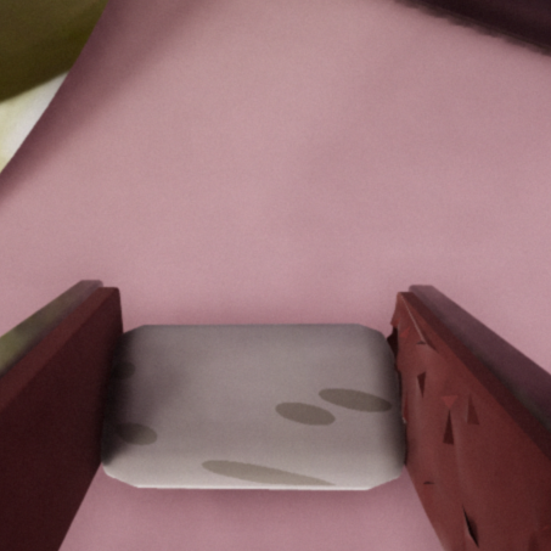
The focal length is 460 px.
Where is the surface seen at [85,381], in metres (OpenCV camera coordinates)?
(-0.024, 0.013, 0.055)

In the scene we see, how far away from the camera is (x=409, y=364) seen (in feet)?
0.210

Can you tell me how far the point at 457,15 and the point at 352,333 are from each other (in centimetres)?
12.2

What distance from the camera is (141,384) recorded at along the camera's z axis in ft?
0.208

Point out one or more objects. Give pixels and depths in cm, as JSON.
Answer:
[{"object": "speckled grey eraser", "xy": [241, 380], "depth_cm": 6.4}]

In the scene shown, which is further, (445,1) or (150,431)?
(445,1)

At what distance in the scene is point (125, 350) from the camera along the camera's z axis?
6.6 centimetres

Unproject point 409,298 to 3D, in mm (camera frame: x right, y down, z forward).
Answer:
(19, 4, 68)

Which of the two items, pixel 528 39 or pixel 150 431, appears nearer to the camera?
pixel 150 431

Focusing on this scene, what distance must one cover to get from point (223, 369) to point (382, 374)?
22 mm

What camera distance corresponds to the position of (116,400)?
0.063 m

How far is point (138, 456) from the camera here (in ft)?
0.193

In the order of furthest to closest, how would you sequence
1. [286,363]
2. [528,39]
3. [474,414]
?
[528,39], [286,363], [474,414]

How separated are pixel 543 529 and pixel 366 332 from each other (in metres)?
0.038

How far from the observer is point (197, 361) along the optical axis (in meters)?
0.065

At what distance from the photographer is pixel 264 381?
64 millimetres

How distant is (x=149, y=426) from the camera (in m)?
0.061
